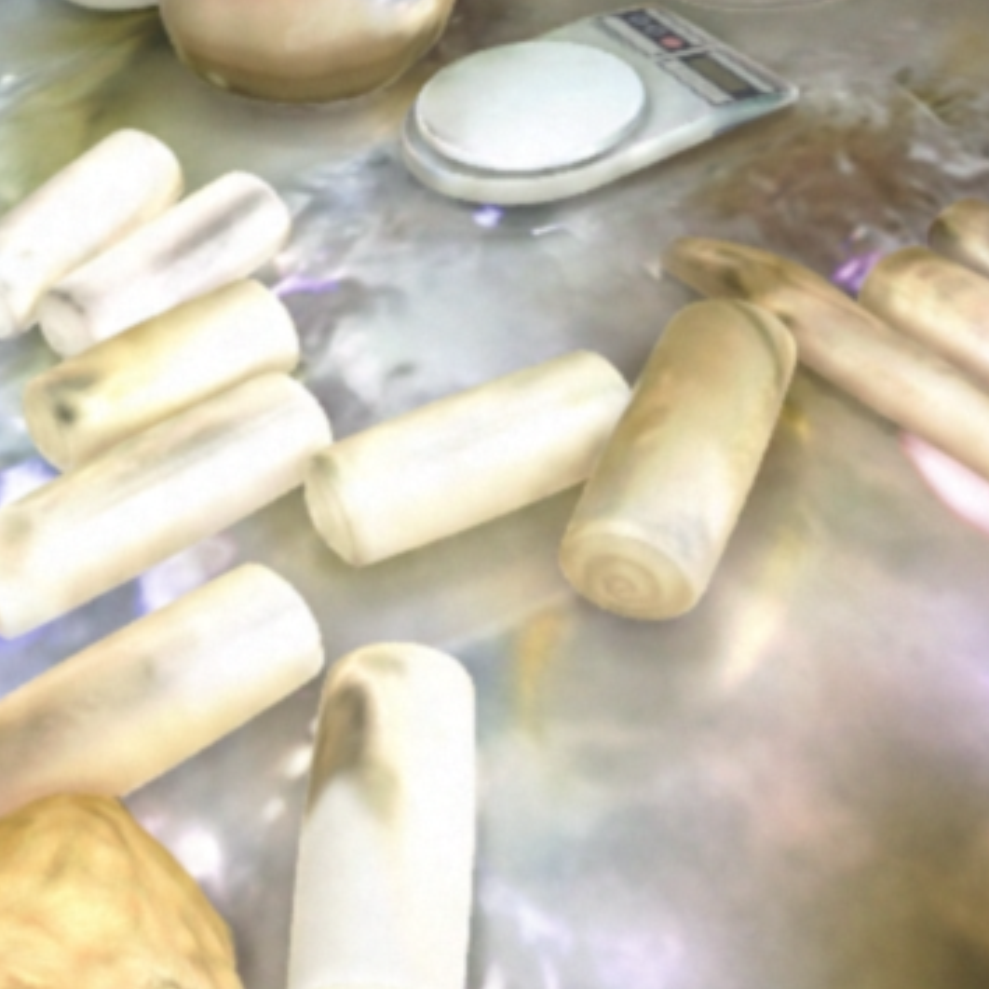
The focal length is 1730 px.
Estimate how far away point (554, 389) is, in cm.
83.8
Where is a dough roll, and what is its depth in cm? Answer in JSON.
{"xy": [554, 414], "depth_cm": 83.1}
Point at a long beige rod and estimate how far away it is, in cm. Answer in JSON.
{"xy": [976, 417], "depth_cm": 82.2}
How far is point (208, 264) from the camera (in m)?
0.99
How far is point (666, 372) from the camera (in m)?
0.83
